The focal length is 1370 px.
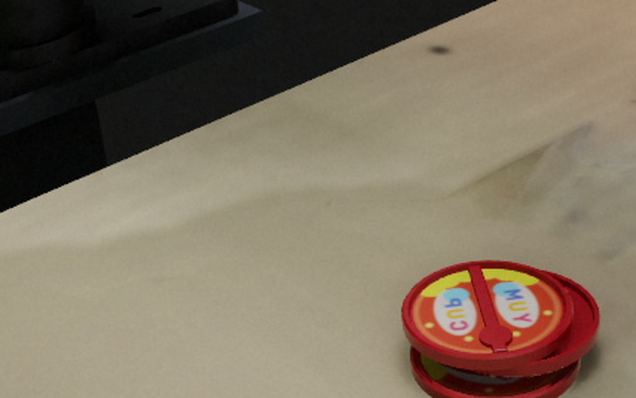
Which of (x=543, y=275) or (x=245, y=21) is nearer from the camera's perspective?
(x=543, y=275)

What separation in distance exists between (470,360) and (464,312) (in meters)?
0.02

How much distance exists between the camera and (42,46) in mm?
583

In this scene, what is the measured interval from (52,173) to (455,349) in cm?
29.3

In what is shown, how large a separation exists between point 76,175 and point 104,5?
8.1 cm

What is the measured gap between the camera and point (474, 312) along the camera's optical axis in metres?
0.40

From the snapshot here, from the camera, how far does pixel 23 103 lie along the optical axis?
58.0 centimetres

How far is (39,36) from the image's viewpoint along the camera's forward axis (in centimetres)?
58.4

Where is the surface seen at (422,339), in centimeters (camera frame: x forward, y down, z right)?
(38.8, 4.0, 3.0)

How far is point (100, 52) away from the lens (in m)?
0.60

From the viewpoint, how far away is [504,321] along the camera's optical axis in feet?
1.29

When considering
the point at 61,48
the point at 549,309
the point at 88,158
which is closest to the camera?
the point at 549,309

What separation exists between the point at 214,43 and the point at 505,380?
0.949ft

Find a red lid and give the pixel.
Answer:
(531, 308)

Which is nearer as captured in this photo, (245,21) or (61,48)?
(61,48)

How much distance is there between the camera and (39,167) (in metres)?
0.62

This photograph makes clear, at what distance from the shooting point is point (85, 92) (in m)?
0.60

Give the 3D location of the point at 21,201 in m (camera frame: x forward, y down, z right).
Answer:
(0.628, 0.001, -0.135)
